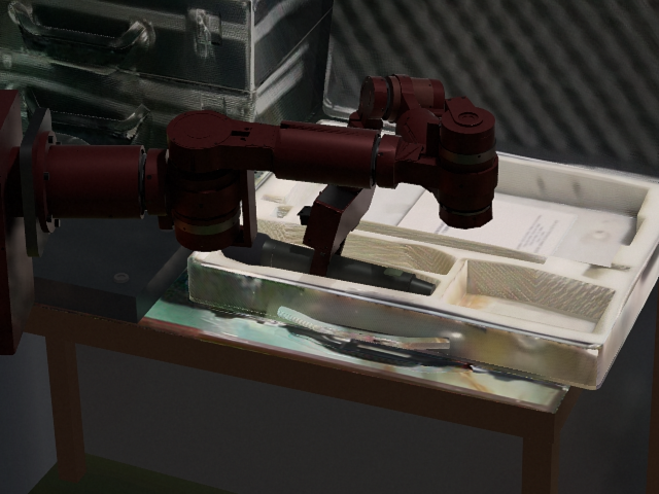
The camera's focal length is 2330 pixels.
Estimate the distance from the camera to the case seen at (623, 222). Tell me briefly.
Maybe 3.44 m.
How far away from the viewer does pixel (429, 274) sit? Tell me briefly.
3.22 m, roughly.
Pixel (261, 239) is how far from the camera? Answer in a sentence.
Pixel (261, 239) sits about 3.26 m away.
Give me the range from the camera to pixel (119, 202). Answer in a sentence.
I'd estimate 2.91 m.
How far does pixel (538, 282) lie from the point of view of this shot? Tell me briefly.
About 3.24 m.
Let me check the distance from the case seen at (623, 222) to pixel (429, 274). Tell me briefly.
Best guess: 0.38 m.
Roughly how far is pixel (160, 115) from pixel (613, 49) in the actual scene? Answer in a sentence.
I get 0.70 m.
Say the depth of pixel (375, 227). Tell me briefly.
Depth: 3.35 m.
